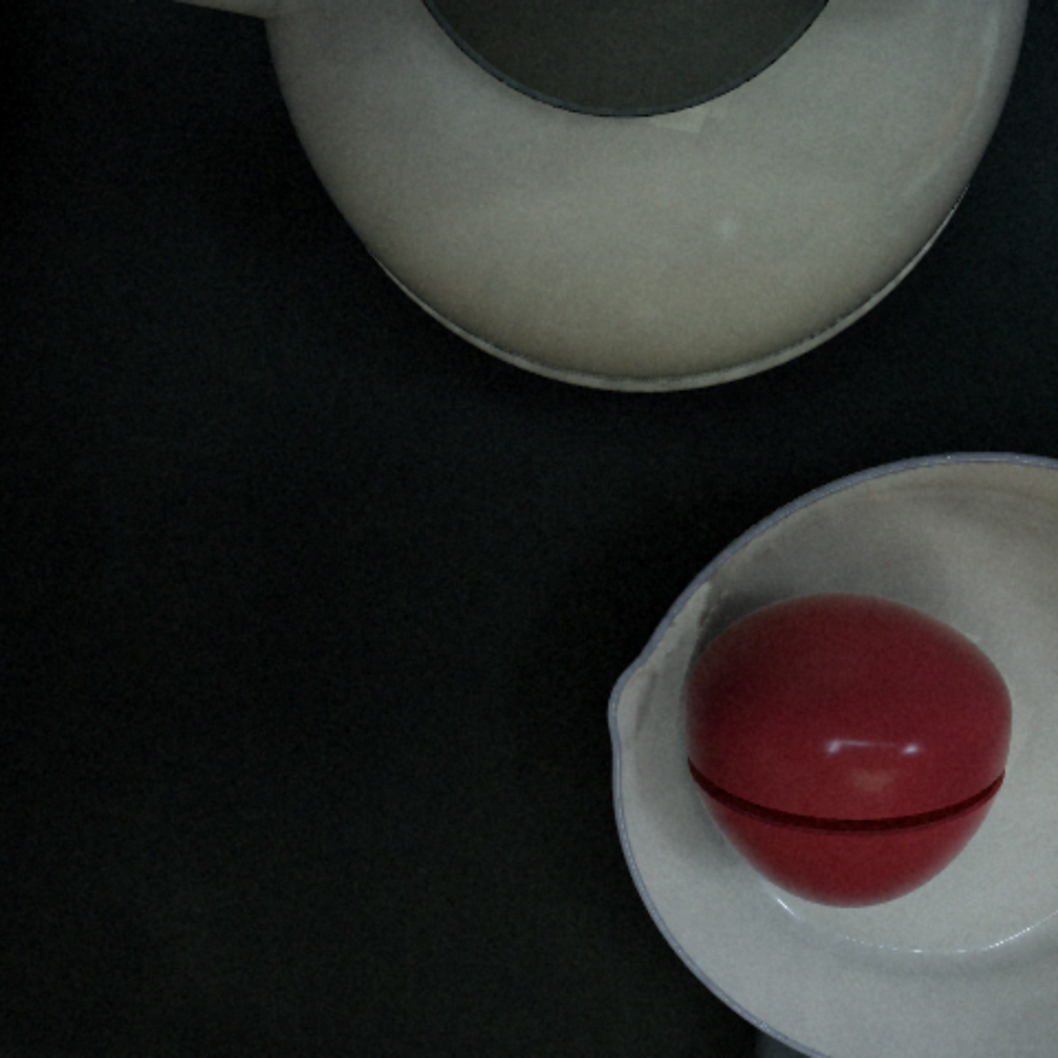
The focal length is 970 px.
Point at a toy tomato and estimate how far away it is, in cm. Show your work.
Position in the image: (801, 708)
Endpoints: (683, 705), (1011, 705)
Apparent size = 1011 - 683 = 328 px
Physical size ≈ 5.1 cm
Depth = focal length · physical size / apparent size = 970 · 5.1 / 328 = 15.1 cm
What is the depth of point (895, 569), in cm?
18.7
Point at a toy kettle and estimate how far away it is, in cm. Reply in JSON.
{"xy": [497, 228], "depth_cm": 13.1}
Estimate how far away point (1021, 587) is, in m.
0.18
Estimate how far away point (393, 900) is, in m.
0.21
